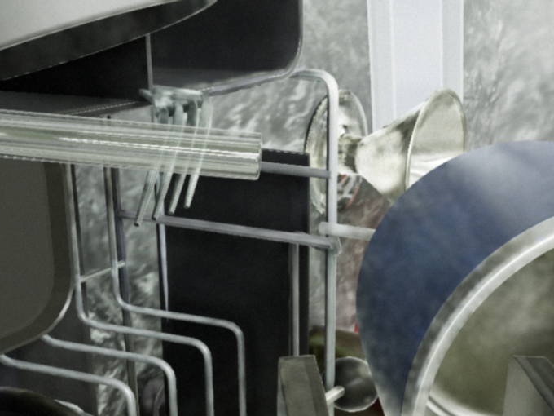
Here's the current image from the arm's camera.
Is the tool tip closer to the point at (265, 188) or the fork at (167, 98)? fork at (167, 98)
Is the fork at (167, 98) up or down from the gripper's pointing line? up
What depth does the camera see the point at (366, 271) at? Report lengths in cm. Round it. 23
